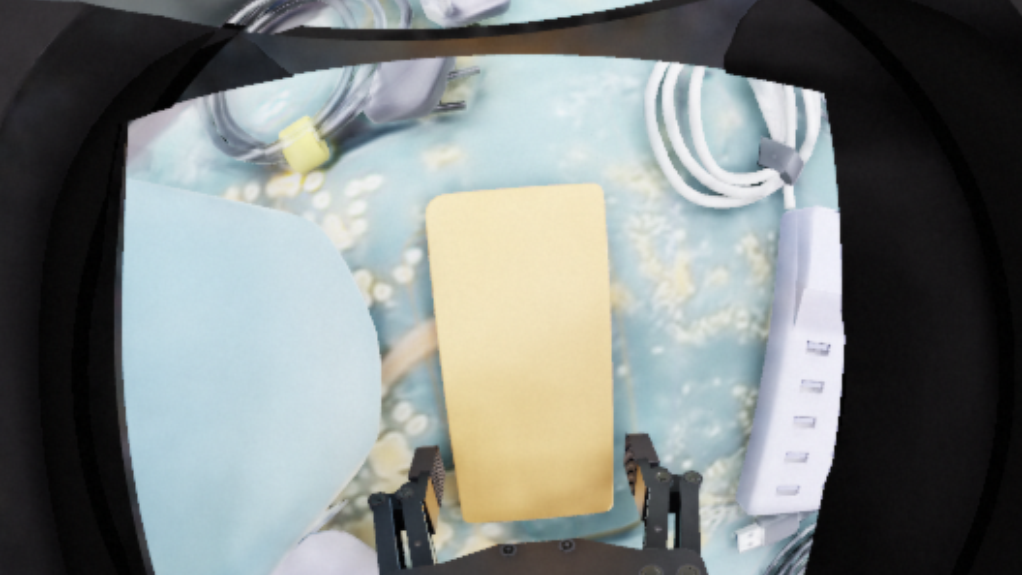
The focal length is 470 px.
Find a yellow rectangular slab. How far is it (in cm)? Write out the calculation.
Position in the image: (488, 297)
Opposite edges: (439, 359), (611, 347)
Apparent span = √((611 - 439)² + (359 - 347)²) = 172 px
True span ≈ 6.7 cm
Depth = focal length × true span / apparent span = 470 × 6.7 / 172 = 18.3 cm
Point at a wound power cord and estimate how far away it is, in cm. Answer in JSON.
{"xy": [463, 6], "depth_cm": 16.3}
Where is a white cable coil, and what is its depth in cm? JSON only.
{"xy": [781, 111], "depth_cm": 16.4}
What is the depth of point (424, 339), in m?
0.194
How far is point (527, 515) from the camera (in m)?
0.189
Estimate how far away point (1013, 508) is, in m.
0.008
